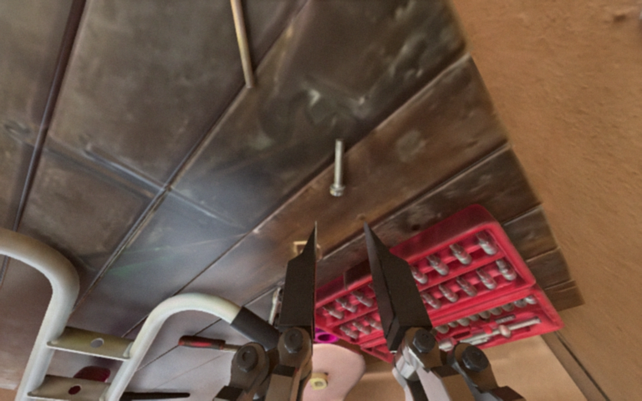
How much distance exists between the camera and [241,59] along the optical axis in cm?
12.8

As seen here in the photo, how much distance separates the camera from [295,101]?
0.466 ft

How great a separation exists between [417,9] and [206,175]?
0.174 meters

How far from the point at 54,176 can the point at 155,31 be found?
6.18 inches

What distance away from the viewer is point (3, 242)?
7.75 inches

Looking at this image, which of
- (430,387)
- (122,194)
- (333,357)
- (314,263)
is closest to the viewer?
(430,387)

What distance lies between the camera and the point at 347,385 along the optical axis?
0.406 meters

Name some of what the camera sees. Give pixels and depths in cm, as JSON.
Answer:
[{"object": "silver bolt", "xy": [335, 190], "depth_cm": 17.1}]

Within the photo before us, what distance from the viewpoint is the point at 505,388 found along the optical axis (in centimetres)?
5.4

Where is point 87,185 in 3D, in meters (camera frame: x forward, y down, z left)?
(0.184, -0.013, 0.194)

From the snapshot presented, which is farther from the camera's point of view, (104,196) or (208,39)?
(104,196)

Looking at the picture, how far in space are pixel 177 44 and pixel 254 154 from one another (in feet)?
0.242

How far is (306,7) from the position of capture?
11.4cm

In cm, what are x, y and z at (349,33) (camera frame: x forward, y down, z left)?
(12.1, -9.1, -1.5)

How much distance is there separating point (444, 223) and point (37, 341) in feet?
1.569

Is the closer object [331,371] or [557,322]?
[557,322]

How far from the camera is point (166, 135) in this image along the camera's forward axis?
0.157 metres

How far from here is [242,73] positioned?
0.133 m
